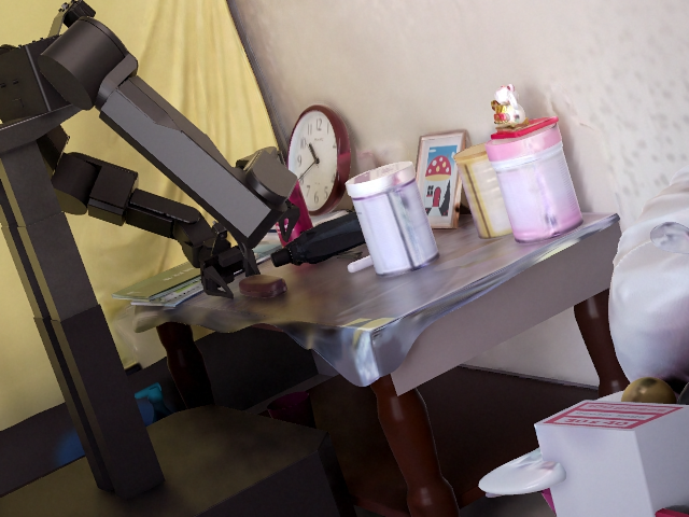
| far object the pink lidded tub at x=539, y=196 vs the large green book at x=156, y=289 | the large green book |
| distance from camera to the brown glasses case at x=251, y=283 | 277 cm |
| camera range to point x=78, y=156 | 297 cm |
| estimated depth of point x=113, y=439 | 250 cm |
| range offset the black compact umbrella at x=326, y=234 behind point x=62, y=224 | 44 cm |
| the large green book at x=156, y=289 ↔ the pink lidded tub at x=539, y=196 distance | 93 cm |
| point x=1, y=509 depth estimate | 270 cm |
